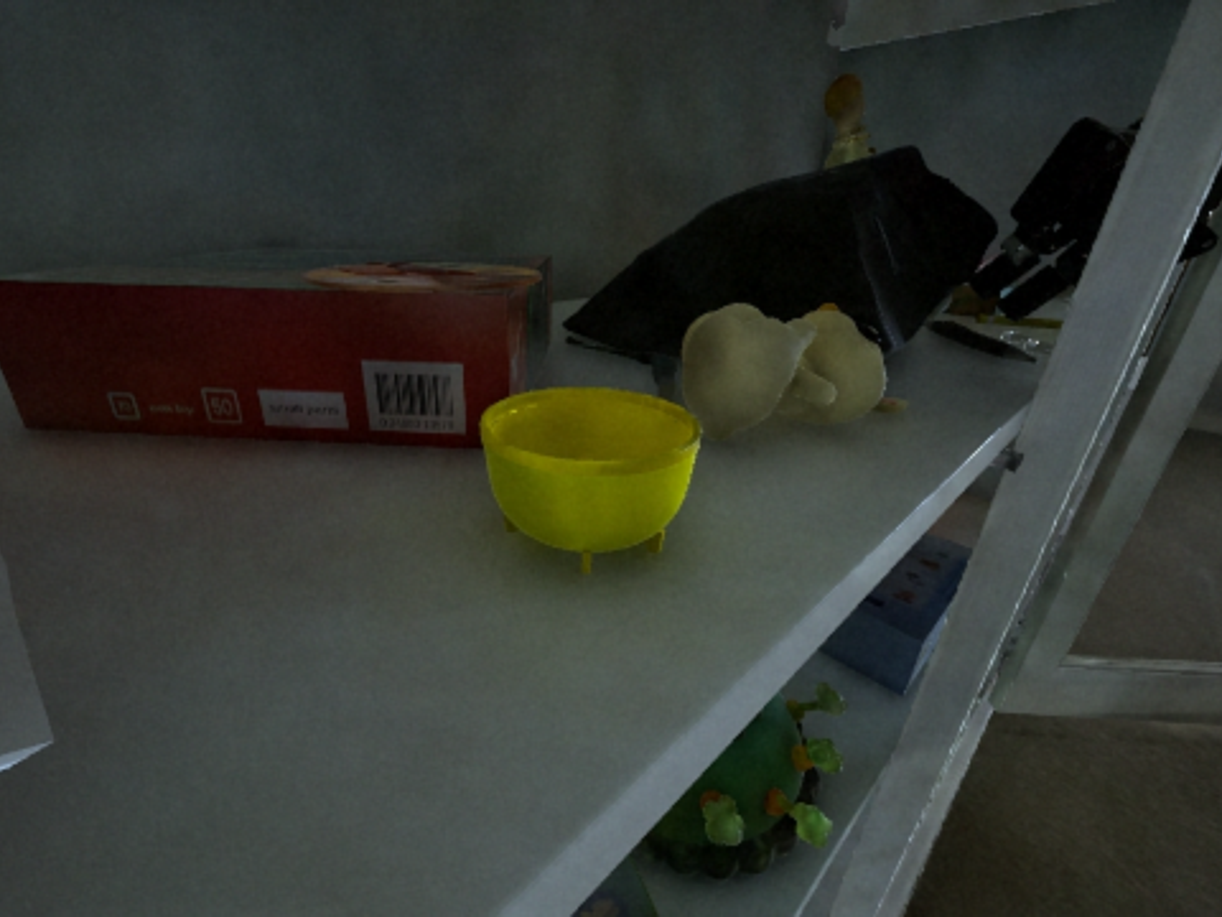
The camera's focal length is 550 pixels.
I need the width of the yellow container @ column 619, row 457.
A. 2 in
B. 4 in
A
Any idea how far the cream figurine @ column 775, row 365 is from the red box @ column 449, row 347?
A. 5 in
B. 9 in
A
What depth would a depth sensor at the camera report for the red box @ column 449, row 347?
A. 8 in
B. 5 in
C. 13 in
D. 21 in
A
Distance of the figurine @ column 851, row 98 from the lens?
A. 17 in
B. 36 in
A
